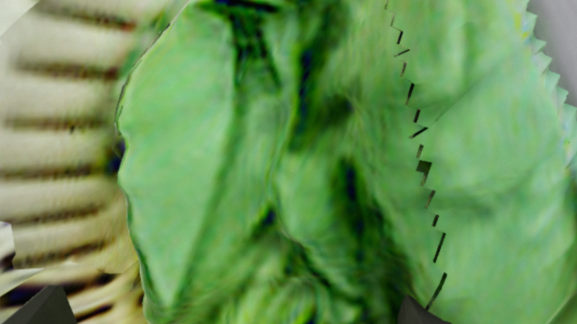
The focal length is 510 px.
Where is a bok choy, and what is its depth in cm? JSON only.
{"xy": [302, 86], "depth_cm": 10.3}
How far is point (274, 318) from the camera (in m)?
0.110
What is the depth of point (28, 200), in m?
0.099
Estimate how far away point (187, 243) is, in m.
0.100
